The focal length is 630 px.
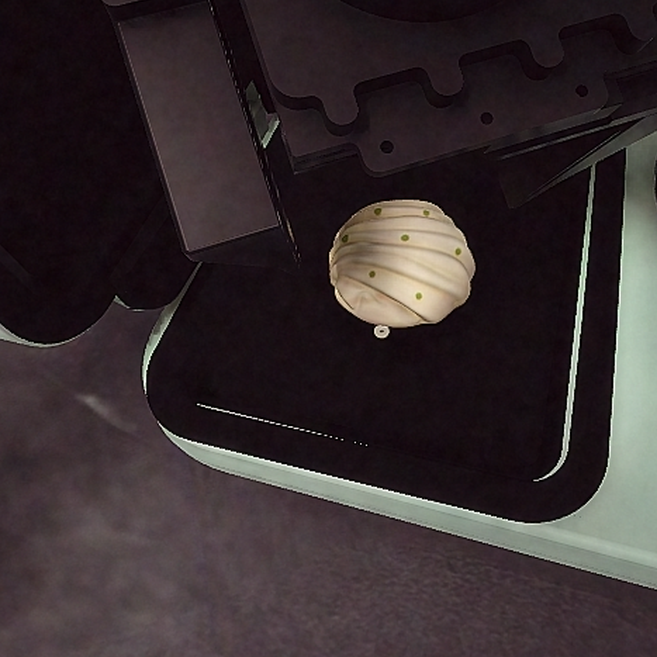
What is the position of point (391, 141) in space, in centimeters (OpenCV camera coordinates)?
(1.2, -3.4, 11.3)

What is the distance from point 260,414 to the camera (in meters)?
0.233

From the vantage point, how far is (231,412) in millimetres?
231

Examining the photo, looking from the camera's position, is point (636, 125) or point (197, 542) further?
point (197, 542)

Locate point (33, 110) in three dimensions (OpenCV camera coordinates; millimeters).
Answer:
(-91, -68, 197)

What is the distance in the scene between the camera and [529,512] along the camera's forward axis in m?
0.198

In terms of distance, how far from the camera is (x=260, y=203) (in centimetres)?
13.0

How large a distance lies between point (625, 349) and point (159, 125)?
180 mm

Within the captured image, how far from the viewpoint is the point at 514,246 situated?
0.875 ft

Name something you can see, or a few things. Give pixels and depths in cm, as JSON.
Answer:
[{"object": "cream twisted bun", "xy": [383, 253], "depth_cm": 23.0}]

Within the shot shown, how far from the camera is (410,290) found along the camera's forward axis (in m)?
0.230

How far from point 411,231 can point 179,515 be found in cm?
15.2

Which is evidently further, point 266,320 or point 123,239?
point 266,320

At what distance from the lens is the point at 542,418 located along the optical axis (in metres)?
0.224

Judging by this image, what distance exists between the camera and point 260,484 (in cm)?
27.4

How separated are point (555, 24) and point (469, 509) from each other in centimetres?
14.6

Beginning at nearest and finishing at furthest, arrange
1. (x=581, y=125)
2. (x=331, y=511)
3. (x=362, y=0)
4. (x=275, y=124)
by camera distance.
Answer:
(x=362, y=0) → (x=581, y=125) → (x=331, y=511) → (x=275, y=124)

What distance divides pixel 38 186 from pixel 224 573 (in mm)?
159
